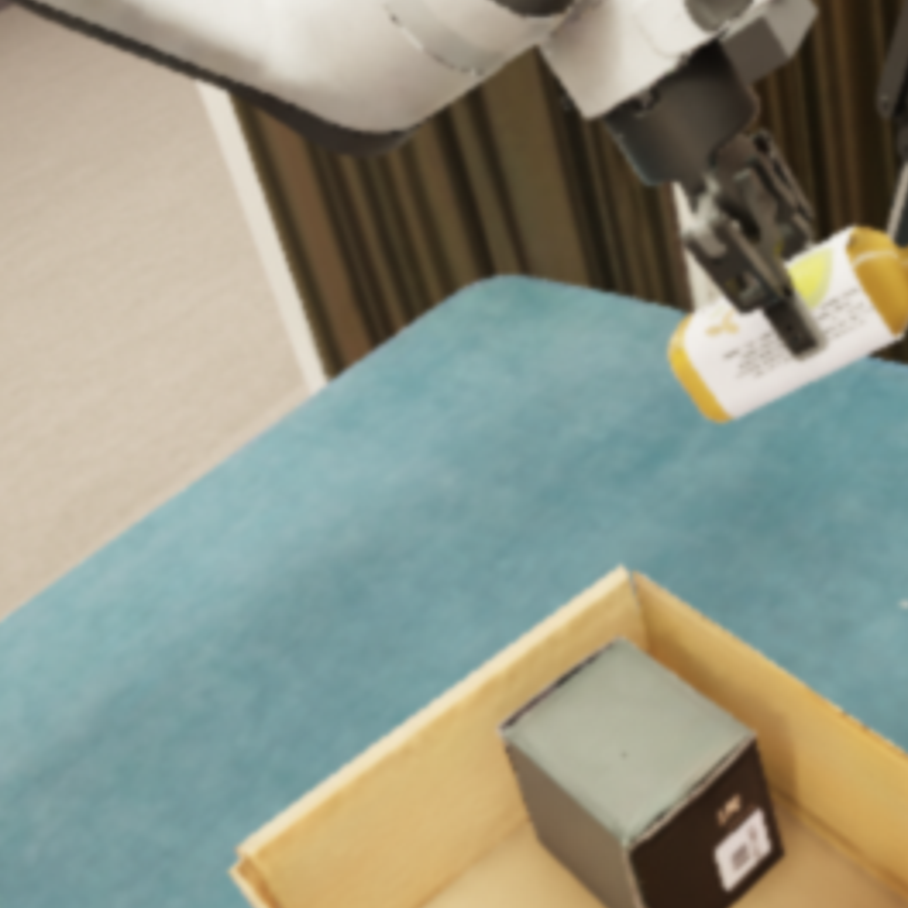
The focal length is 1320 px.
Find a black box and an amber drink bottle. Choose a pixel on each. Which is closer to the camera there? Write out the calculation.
Black box: pixel (634, 785), depth ≈ 63.4 cm
Amber drink bottle: pixel (858, 321), depth ≈ 70.8 cm
Compare the depths: 63.4 < 70.8
Closer: black box
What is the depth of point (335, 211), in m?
1.45
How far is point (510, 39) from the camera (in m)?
0.59
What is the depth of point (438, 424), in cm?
110.4
